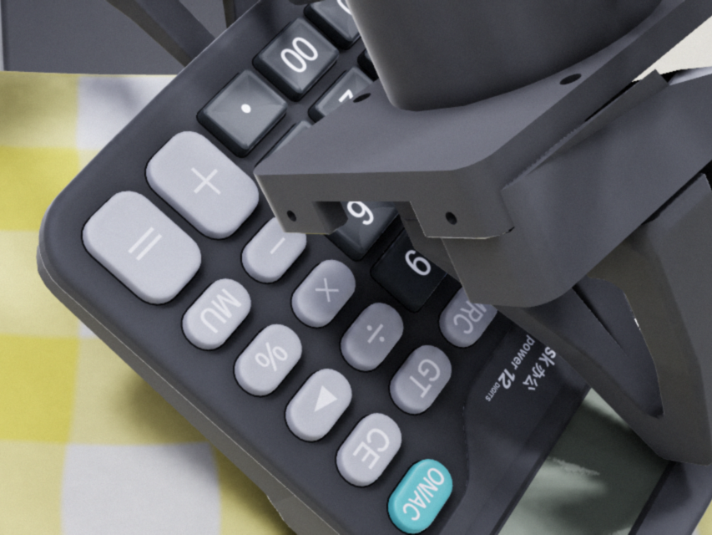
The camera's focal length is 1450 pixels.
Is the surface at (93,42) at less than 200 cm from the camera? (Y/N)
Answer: Y
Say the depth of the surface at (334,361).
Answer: 30.7 cm
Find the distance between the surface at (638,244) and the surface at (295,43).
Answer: 11.0 cm
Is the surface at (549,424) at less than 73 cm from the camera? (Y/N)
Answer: Y
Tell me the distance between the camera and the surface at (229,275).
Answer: 30.4 cm
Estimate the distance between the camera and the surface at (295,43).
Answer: 33.3 cm
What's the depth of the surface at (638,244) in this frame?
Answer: 25.7 cm
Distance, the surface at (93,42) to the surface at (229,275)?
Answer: 68.9 cm
